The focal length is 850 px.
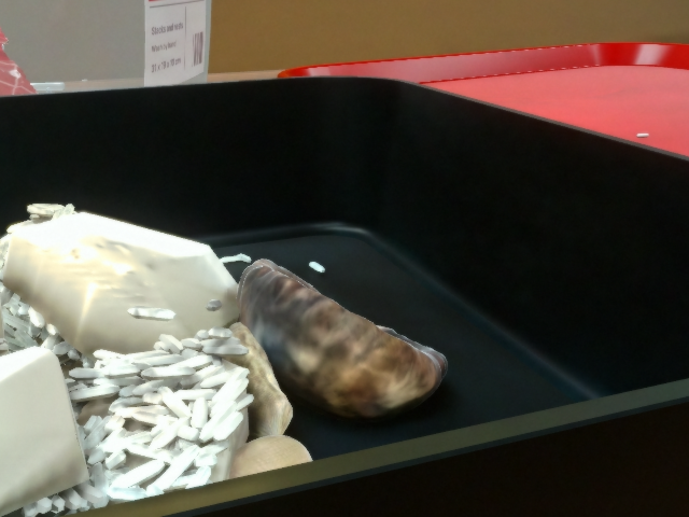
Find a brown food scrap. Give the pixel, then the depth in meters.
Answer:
[351, 349], 0.130 meters

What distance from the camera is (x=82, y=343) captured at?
0.142 m

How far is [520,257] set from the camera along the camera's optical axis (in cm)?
16.6

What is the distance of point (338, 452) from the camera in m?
0.130

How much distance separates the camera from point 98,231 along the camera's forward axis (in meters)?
0.155

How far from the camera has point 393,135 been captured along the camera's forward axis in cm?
22.2

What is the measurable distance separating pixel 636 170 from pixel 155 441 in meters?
0.085

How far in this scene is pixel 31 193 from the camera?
212mm

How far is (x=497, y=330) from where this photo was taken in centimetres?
17.0

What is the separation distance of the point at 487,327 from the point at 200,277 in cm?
5.9

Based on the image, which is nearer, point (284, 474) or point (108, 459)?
point (284, 474)

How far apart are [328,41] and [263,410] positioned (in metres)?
0.569

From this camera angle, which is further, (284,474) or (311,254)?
(311,254)

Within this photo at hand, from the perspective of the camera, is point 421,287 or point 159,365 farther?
point 421,287

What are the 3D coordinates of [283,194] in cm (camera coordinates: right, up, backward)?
(-1.7, 1.8, -23.5)

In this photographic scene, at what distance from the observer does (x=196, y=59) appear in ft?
1.298

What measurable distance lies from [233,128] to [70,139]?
0.137ft

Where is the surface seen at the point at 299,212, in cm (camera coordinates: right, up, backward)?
(-1.2, 1.3, -23.7)
